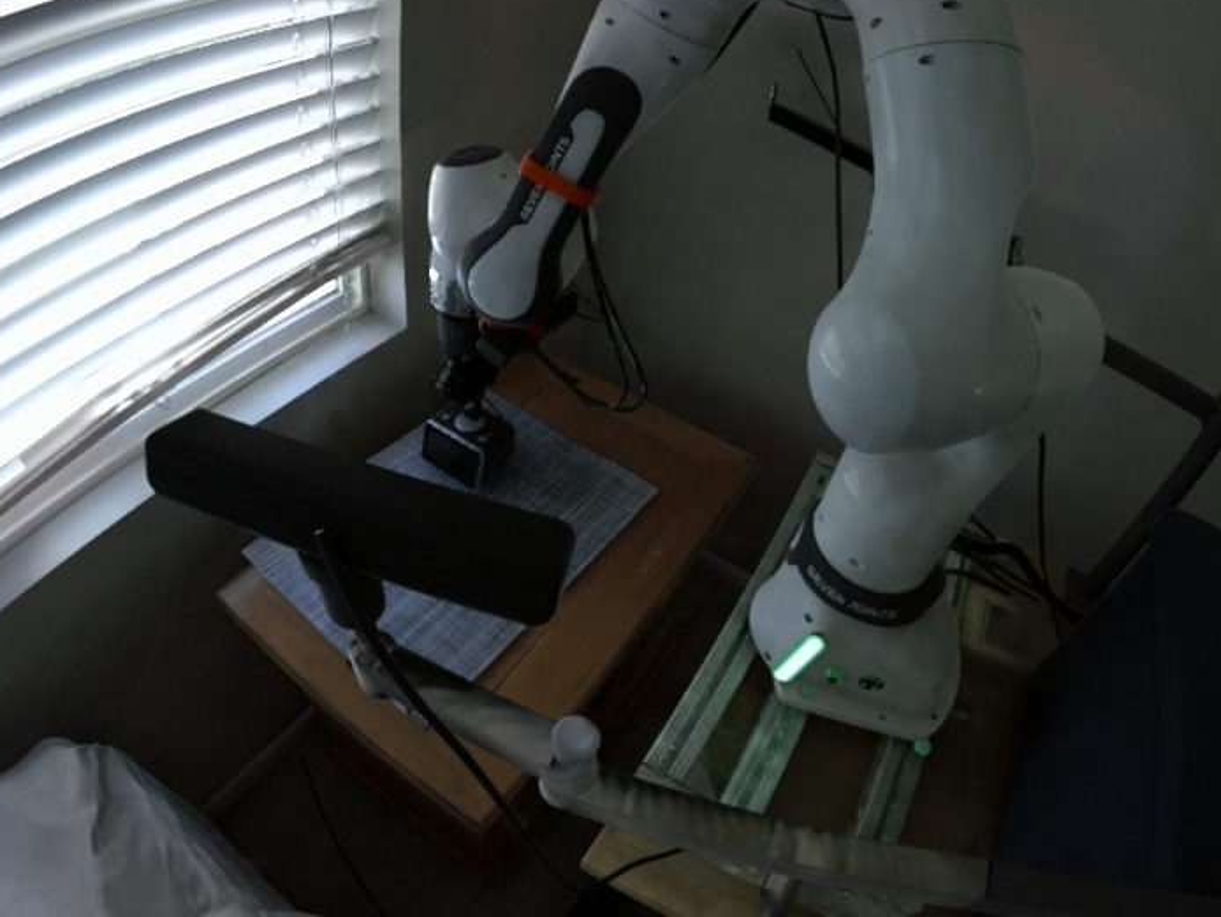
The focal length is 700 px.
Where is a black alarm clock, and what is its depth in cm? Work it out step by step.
Position in the image: (467, 453)
Edge pixels: (429, 419), (502, 463)
Size in the image = sqrt((502 - 429)^2 + (463 - 419)^2) = 85 px
Real size: about 11.4 cm
Distance = focal length * real size / size in the image = 700 * 11.4 / 85 = 93.9 cm
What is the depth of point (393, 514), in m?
0.23
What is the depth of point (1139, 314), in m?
0.81
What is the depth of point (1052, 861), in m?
0.39
